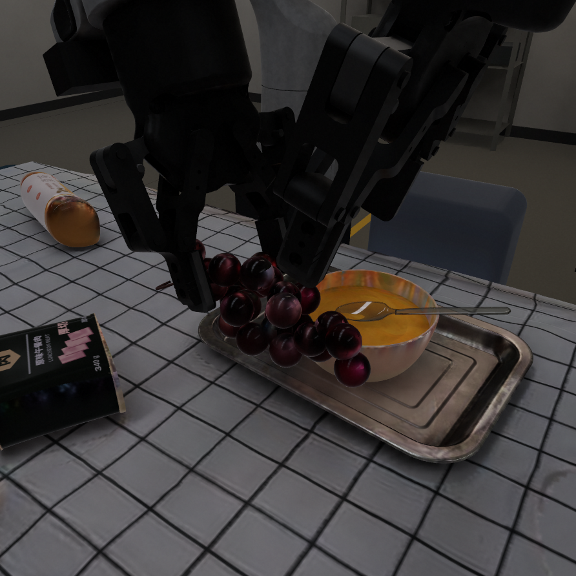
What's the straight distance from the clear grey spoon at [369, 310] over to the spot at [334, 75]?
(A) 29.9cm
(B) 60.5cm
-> A
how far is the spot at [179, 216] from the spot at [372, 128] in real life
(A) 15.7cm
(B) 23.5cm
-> A
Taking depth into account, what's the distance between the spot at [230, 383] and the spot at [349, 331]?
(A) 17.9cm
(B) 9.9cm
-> A
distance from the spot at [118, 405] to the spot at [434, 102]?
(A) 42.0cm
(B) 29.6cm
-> B
